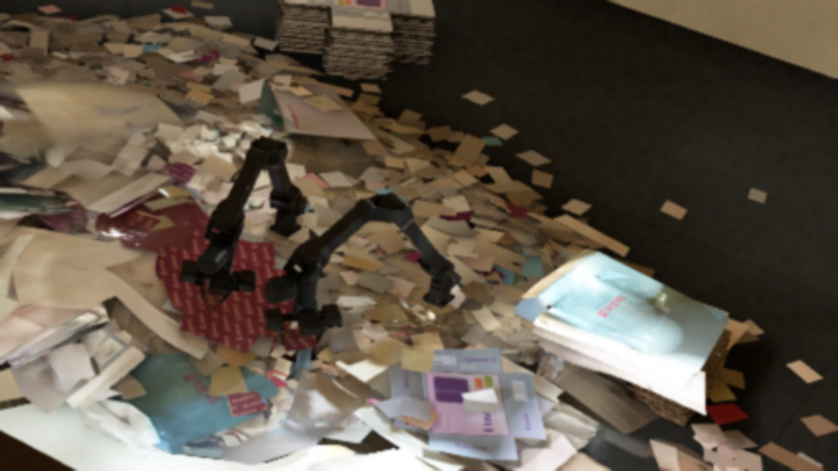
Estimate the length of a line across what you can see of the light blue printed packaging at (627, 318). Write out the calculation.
Physical span ≈ 47.8 cm
Endpoints: (546, 278), (706, 358)
Apparent span = √((706 − 546)² + (358 − 278)²) = 179 px
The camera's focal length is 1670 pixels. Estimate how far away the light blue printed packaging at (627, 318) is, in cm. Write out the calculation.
Distance = focal length × physical span / apparent span = 1670 × 47.8 / 179 = 446.0 cm
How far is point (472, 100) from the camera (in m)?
5.628
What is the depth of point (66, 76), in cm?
519.3
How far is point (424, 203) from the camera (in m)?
4.852
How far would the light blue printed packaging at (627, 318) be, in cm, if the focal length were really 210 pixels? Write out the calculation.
Distance = focal length × physical span / apparent span = 210 × 47.8 / 179 = 56.1 cm
